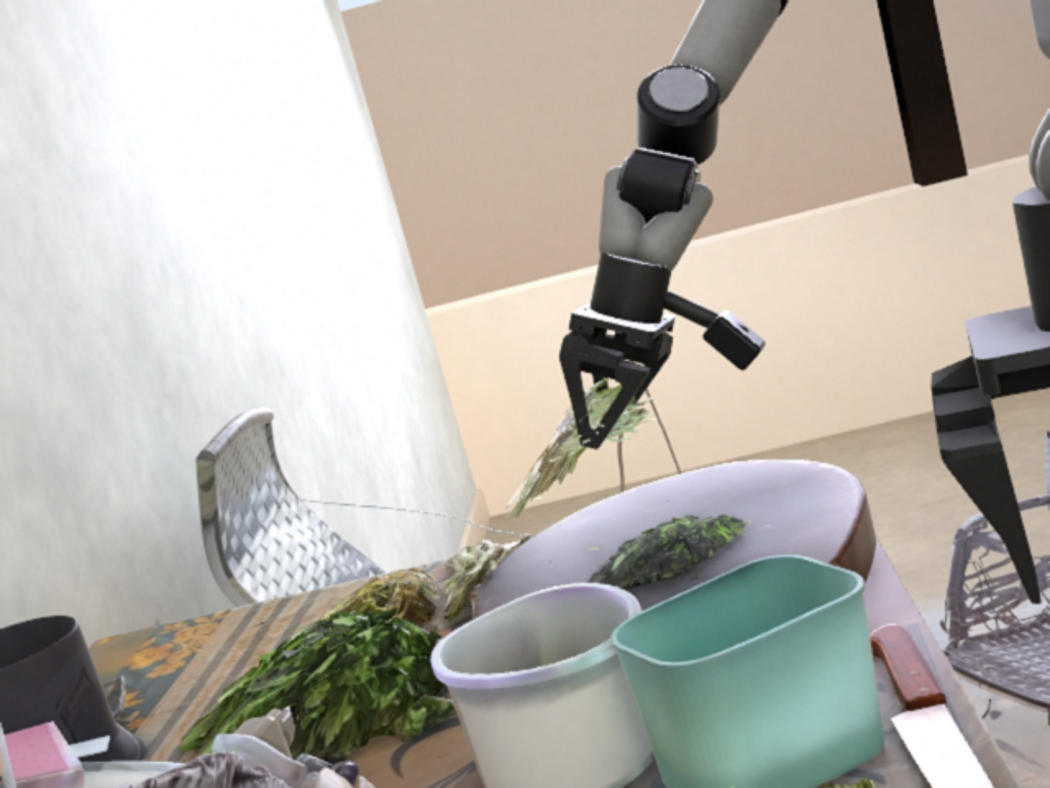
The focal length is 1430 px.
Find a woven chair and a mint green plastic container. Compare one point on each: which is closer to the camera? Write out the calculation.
Woven chair: at (1011, 677), depth ≈ 218.9 cm
Mint green plastic container: at (742, 677), depth ≈ 86.4 cm
Compare the depths: 86.4 < 218.9
Answer: mint green plastic container
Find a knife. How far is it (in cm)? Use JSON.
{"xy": [921, 729], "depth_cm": 92.4}
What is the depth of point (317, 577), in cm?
203.8
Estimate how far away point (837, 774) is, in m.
0.91
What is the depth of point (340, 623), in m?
1.23
